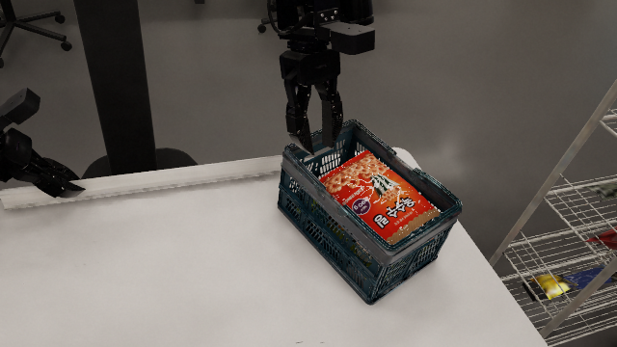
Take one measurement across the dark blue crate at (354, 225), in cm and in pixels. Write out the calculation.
True size ≈ 25.0 cm
Opposite edges: (313, 247), (404, 162)
Apparent size = sqrt((404 - 313)^2 + (247 - 162)^2) = 125 px
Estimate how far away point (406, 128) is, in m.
2.578
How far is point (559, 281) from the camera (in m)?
1.328
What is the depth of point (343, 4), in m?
0.715
